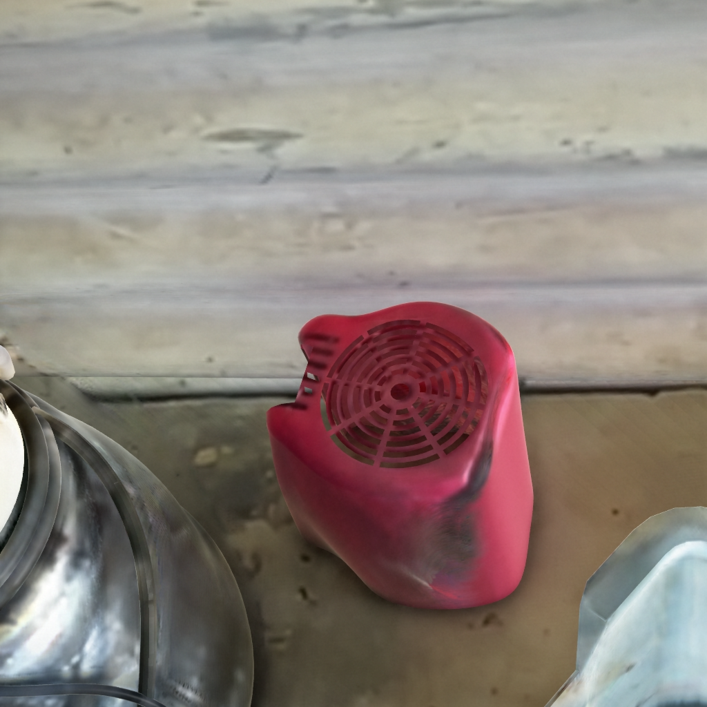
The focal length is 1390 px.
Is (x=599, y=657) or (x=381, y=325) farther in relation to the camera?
(x=381, y=325)

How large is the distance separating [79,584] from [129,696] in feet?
0.135

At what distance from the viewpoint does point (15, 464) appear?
458mm

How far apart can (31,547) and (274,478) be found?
0.201m

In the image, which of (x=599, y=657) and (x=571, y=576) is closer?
(x=599, y=657)

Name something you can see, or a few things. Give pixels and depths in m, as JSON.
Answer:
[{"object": "red plastic motor cover", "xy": [390, 383], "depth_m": 0.532}]

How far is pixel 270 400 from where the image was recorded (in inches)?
26.30

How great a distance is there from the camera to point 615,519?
60.4 centimetres

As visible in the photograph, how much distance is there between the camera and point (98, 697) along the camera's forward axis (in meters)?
0.484

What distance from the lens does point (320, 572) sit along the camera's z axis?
2.008 feet

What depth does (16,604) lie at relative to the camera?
0.455m

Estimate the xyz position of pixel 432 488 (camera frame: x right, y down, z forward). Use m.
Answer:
(0.029, 0.049, 0.508)

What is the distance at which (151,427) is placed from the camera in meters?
0.671

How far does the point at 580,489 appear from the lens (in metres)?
0.615

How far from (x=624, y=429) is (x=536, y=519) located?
6.0 cm

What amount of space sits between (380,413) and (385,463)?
0.115 m

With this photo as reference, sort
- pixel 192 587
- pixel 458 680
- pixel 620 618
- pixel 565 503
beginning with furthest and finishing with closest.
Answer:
pixel 565 503
pixel 458 680
pixel 192 587
pixel 620 618

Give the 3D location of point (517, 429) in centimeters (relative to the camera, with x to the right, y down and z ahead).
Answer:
(6.5, 3.0, 55.5)
